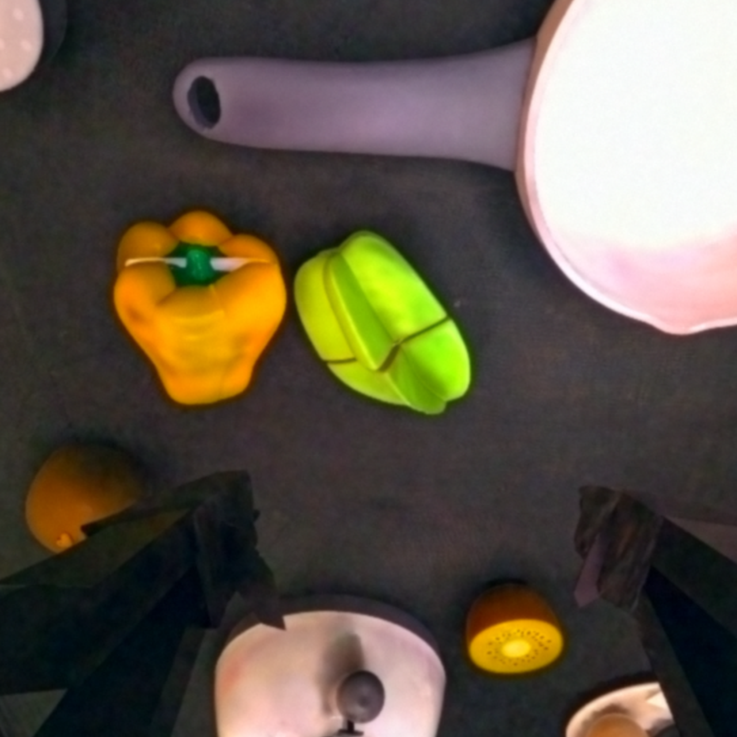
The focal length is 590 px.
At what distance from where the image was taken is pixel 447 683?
0.35m

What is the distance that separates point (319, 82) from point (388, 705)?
0.26m

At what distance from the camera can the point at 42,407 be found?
246mm

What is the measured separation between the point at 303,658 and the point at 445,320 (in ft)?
0.62

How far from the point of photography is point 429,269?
0.679 feet

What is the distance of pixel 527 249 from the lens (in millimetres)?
202

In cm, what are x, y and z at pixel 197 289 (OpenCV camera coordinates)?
(-4.8, -2.2, 16.8)

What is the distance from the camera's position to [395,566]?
0.973 ft

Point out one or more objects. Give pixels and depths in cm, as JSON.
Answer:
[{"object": "kiwi", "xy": [527, 622], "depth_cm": 27.3}, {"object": "bell pepper", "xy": [174, 326], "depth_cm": 16.4}, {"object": "green toy food", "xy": [368, 288], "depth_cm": 18.0}]

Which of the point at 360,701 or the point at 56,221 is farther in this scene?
the point at 360,701

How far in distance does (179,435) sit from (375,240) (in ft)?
0.43

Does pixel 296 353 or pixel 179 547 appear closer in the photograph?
pixel 179 547

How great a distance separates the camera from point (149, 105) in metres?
0.18

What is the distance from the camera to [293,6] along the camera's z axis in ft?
0.54

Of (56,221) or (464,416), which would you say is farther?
(464,416)

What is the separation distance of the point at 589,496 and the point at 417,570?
0.634 ft

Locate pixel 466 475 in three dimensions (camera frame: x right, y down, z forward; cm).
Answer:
(4.3, 4.7, 26.1)

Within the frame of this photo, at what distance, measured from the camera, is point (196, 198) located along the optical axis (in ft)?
0.64
